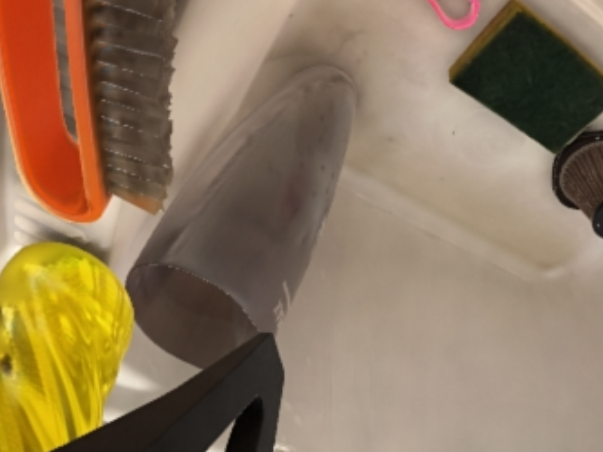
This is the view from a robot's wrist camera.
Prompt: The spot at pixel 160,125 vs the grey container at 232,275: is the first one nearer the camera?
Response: yes

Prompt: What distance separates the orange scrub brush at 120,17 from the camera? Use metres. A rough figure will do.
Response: 0.10 metres

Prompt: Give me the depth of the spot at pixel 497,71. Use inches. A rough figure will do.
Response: 13 inches

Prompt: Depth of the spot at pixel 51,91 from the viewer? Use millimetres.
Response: 134 millimetres

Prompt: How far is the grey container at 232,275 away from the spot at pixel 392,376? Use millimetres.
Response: 178 millimetres

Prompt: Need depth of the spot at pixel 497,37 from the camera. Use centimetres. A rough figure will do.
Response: 32 centimetres

